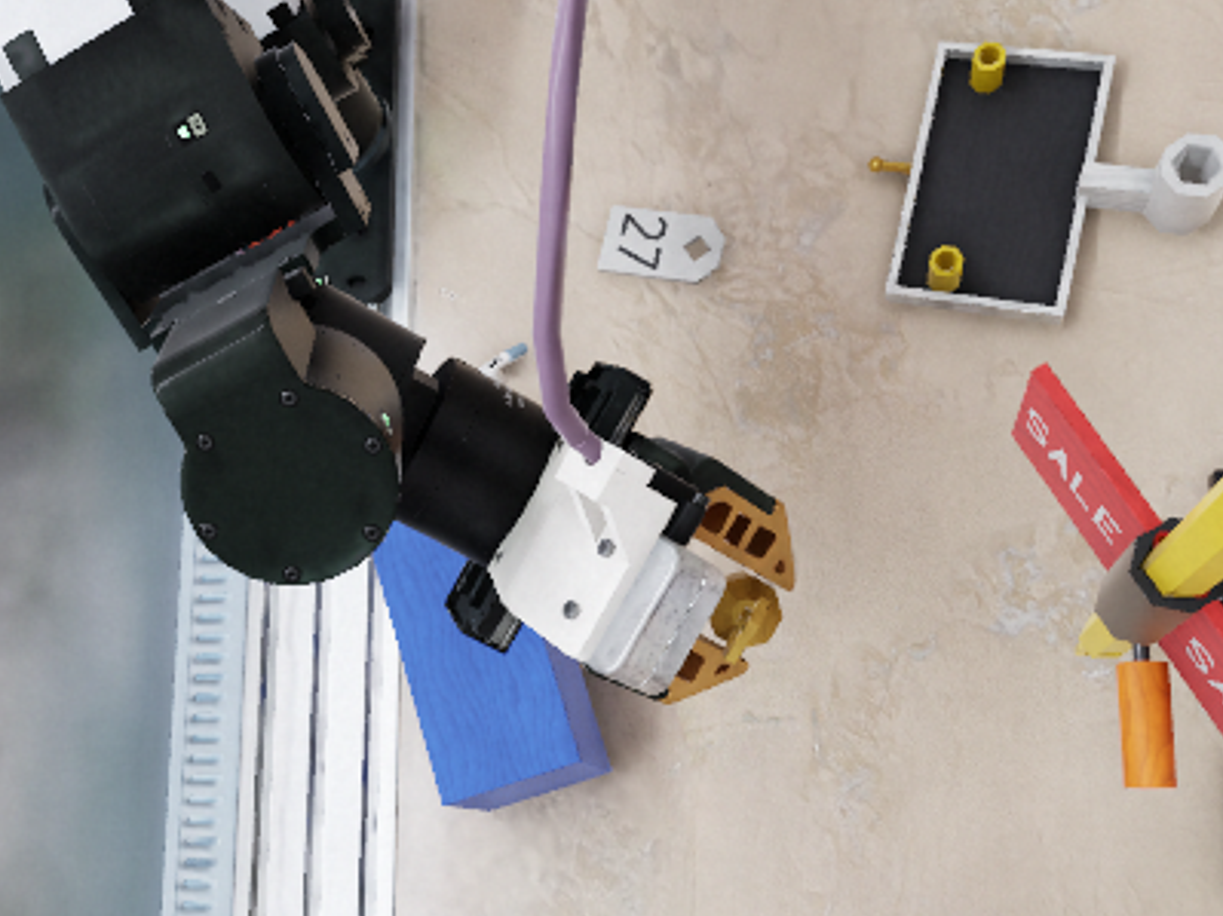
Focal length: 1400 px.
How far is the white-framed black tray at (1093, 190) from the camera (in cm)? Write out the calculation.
True span: about 16.1 cm
Endpoints: (870, 161), (1216, 207)
Apparent span = sqrt((1216 - 870)^2 + (207 - 161)^2) = 349 px
Distance = focal length * true span / apparent span = 1400 * 16.1 / 349 = 64.6 cm
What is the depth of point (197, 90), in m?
0.389
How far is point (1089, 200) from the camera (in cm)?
68.2
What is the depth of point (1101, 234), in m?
0.685
